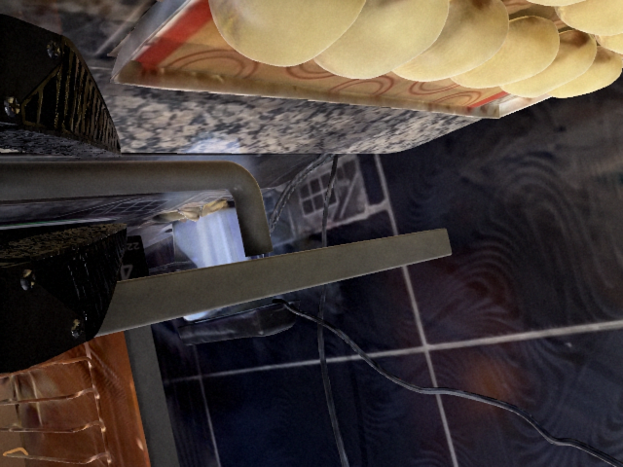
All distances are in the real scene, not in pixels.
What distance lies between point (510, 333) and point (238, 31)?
45.4 cm

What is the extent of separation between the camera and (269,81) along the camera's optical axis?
304 millimetres

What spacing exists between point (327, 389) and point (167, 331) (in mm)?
419

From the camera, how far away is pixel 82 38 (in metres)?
0.226

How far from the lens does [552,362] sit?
53.3 centimetres

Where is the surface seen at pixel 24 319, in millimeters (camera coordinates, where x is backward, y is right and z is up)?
(-129, -63, -19)

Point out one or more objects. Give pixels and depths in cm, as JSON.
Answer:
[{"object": "black slotted box", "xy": [197, 333], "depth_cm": 82.3}, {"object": "grey cable", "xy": [298, 176], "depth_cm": 65.7}, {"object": "crumpled beige scrap", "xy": [170, 217], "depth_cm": 75.2}, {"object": "oven door", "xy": [326, 266], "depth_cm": 29.9}]

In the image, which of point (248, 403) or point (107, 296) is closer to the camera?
point (107, 296)

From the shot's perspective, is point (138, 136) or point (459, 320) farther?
point (459, 320)

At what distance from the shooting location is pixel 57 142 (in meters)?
0.156

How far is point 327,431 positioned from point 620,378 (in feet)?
1.224

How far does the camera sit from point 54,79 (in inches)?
5.77

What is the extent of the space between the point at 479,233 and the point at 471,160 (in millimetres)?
72

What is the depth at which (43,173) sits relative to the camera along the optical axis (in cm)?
21.1

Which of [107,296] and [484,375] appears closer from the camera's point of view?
[107,296]

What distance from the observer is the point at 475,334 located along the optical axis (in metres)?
0.584

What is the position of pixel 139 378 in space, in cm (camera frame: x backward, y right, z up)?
(-64.5, -19.0, -16.1)

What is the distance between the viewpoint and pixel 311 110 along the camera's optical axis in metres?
0.382
